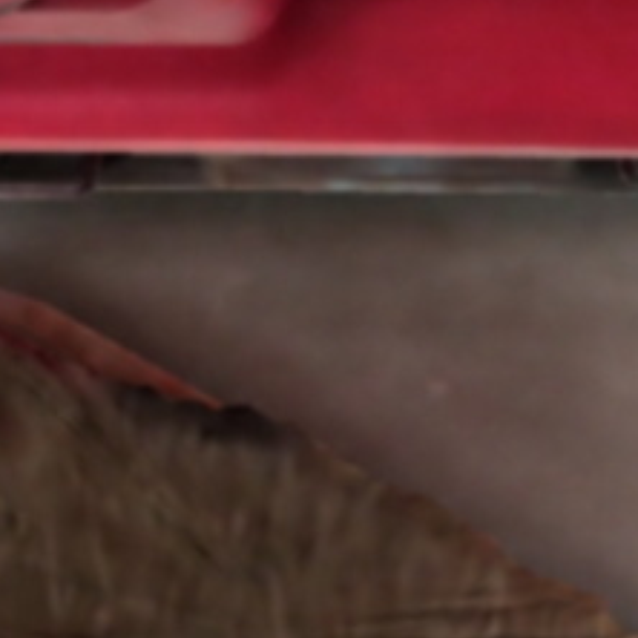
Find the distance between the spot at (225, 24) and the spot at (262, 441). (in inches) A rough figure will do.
2 inches
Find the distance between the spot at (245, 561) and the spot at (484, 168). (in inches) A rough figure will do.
2 inches
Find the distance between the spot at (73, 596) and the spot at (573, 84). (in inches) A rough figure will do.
3 inches
